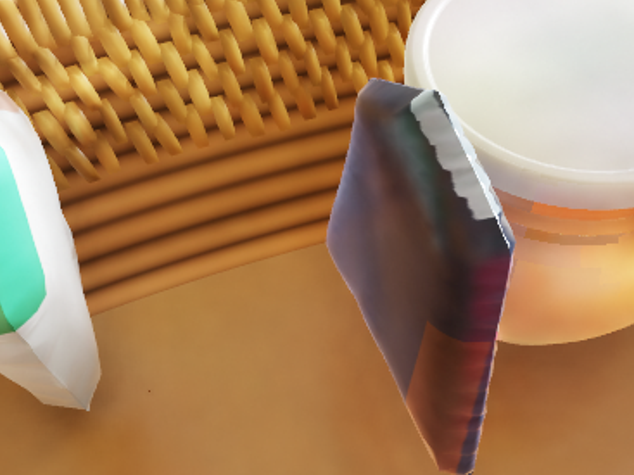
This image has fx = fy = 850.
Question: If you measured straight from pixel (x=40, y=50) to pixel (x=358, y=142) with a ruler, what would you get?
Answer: roughly 10.6 centimetres

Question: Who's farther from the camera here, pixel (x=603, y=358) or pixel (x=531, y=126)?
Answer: Pixel (x=603, y=358) is deeper.

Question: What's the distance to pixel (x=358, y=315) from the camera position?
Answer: Maybe 24.9 centimetres.

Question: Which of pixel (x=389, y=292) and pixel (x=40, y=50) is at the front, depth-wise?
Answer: That would be pixel (x=389, y=292).

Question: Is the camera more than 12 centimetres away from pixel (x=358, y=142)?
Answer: yes

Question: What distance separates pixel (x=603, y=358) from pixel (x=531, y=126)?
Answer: Around 9.3 centimetres, point to point.

